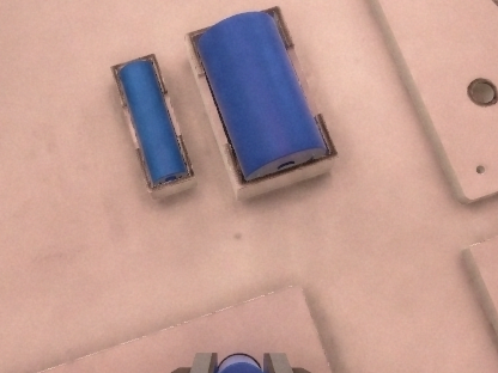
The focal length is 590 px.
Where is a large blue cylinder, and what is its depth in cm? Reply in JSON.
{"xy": [243, 75], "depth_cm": 21.5}
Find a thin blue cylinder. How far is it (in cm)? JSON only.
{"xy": [152, 117], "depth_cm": 23.0}
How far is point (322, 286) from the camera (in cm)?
22.8
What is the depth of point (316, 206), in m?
0.236
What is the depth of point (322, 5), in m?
0.258
